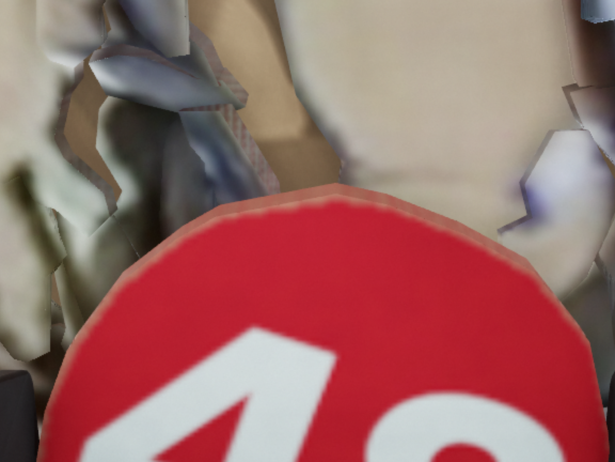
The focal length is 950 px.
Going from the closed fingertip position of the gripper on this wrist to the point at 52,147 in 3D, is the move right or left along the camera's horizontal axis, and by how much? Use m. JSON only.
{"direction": "left", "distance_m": 0.031}

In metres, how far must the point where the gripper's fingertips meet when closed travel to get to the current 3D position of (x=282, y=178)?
0.044

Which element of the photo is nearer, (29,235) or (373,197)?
(373,197)

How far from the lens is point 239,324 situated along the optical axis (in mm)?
86

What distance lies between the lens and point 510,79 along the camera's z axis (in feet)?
0.379

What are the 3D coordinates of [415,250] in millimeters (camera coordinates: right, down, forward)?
(9, 2, 83)

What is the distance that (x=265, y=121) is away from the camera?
0.415 feet

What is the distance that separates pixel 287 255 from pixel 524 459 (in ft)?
0.099

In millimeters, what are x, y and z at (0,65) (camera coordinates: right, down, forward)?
(-35, -19, 110)

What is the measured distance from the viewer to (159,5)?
0.101 m

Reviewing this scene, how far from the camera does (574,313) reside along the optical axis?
0.118m

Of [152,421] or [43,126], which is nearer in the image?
[152,421]

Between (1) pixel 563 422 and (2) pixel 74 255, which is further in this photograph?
(2) pixel 74 255

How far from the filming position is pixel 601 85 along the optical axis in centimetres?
11.2

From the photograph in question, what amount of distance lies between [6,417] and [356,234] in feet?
0.111

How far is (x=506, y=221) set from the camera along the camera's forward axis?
120mm

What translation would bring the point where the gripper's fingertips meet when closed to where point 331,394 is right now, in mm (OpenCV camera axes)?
(1, -4, -4)

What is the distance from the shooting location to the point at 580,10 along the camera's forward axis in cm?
11.1

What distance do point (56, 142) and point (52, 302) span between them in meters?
0.022

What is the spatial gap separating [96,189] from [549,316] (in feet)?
0.183

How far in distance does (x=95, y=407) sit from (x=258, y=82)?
53 mm

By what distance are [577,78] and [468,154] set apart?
0.016 m

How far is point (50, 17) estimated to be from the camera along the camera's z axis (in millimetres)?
103

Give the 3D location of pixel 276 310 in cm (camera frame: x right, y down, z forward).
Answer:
(-0.3, 0.7, 8.5)
